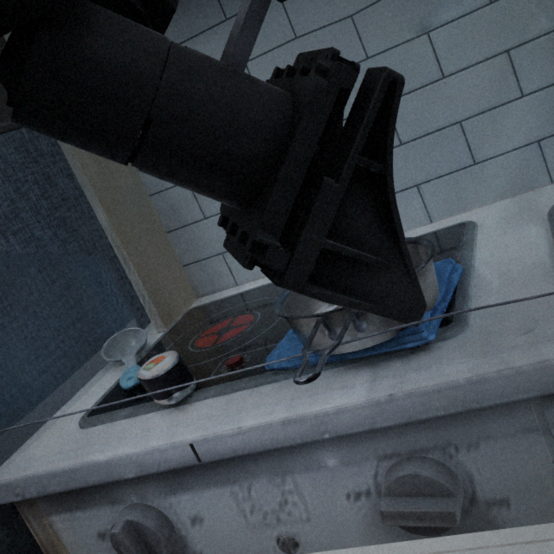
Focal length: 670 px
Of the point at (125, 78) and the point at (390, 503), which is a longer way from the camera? The point at (390, 503).
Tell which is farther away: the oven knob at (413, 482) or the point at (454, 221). The point at (454, 221).
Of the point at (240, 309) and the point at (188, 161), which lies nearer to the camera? The point at (188, 161).
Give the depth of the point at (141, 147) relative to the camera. 268 millimetres.
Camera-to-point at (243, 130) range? 271 millimetres.
